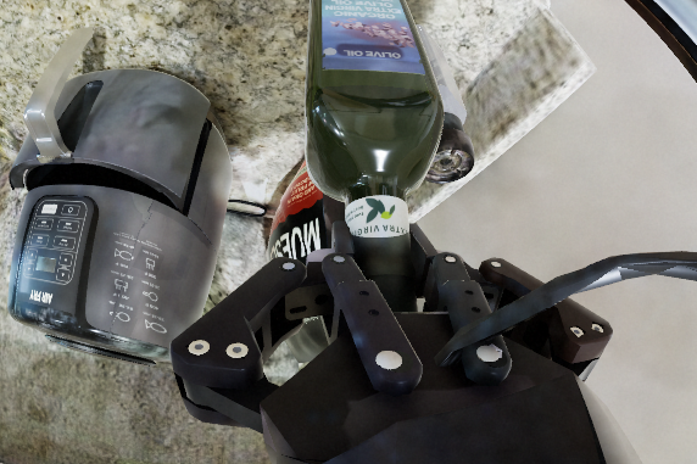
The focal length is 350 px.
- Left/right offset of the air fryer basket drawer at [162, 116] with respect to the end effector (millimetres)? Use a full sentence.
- The side-to-side move that centers the gripper on the air fryer basket drawer is 185 mm left.
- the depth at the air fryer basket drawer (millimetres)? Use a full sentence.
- Seen from the camera, the air fryer basket drawer lies at a depth of 327 mm.
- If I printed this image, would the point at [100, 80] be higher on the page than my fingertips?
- Yes.
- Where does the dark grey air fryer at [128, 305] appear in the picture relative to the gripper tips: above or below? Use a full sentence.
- The dark grey air fryer at [128, 305] appears below the gripper tips in the picture.
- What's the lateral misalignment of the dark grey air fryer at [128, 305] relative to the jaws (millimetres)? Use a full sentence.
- In the left-right direction, the dark grey air fryer at [128, 305] is displaced from the claw by 202 mm left.
